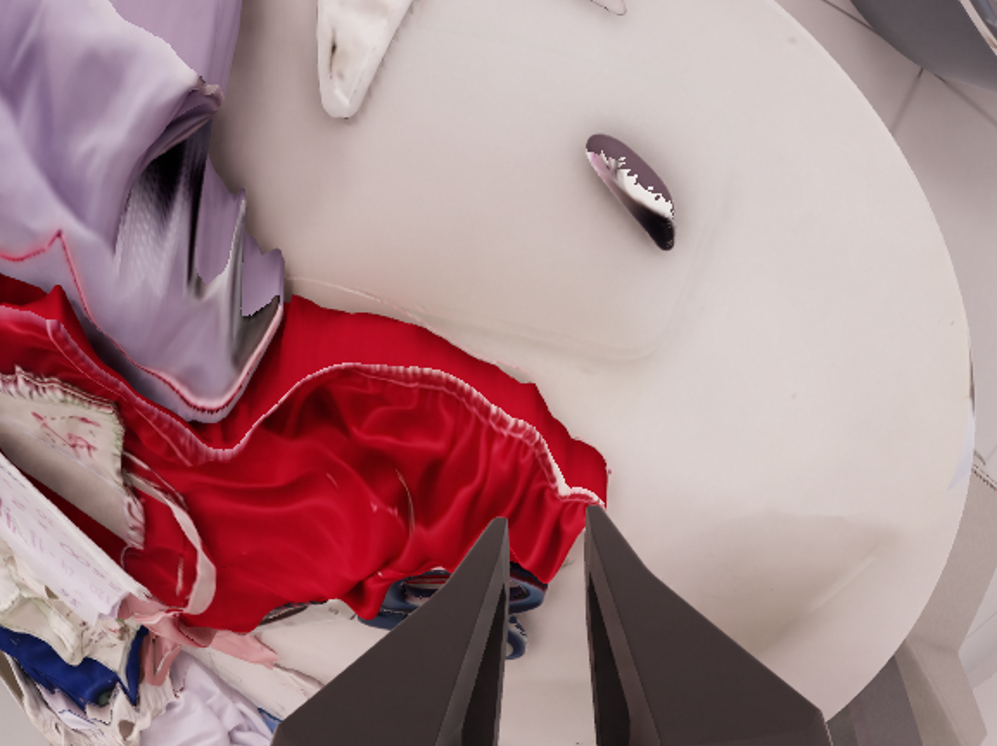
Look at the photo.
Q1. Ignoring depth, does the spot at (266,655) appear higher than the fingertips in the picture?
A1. No.

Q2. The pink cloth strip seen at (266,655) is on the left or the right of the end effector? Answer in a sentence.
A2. To line up with the pink cloth strip seen at (266,655), the gripper must shift left.

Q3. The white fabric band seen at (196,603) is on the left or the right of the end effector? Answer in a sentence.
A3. To line up with the white fabric band seen at (196,603), the gripper must shift left.

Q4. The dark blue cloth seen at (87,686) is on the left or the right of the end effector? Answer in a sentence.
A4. To line up with the dark blue cloth seen at (87,686), the gripper must shift left.

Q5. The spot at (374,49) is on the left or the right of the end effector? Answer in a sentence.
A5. To line up with the spot at (374,49), the gripper must shift left.

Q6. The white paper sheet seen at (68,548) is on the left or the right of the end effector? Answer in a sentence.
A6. To line up with the white paper sheet seen at (68,548), the gripper must shift left.

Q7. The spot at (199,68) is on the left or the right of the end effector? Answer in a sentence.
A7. To line up with the spot at (199,68), the gripper must shift left.

